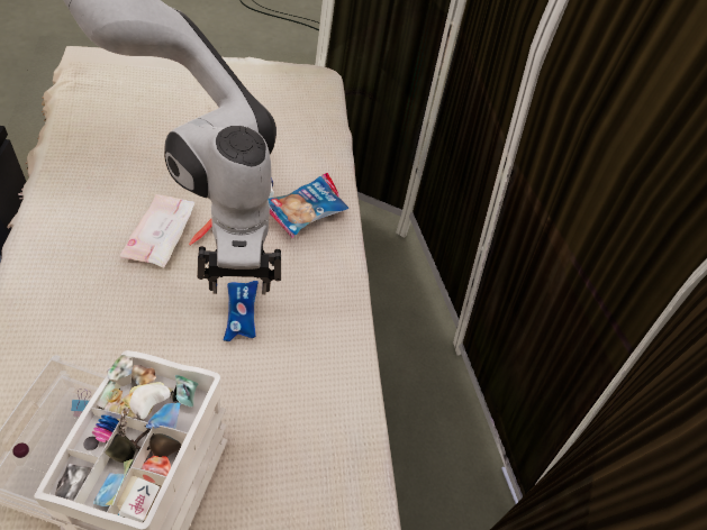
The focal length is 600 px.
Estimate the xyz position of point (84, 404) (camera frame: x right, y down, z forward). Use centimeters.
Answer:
(-41.2, 21.5, 92.4)

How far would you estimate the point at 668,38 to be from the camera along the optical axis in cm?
83.8

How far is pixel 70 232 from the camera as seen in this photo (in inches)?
47.80

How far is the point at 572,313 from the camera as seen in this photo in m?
1.22

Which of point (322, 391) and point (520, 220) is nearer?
point (322, 391)

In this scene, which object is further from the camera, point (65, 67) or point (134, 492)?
point (65, 67)

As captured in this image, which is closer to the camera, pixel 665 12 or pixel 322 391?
pixel 665 12

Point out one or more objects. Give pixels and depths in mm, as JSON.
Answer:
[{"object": "blue wrapped packet", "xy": [241, 294], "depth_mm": 1162}, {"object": "white green packet", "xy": [125, 373], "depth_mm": 813}, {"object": "pink wet wipes pack", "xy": [159, 229], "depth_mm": 1215}, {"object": "blue snack bag", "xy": [290, 210], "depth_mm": 1292}]

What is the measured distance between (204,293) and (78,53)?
83.3cm

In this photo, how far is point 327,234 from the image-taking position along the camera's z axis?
131.0 centimetres

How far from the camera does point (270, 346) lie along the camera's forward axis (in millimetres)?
1124

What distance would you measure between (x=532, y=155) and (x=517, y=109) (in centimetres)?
9.6

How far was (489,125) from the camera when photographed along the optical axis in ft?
4.63

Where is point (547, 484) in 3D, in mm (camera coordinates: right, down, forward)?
(334, 377, 1034)

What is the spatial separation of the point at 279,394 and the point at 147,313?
0.29 metres

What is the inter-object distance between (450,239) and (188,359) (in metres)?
1.02

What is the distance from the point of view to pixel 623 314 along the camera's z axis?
106.6cm

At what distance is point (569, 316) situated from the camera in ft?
4.06
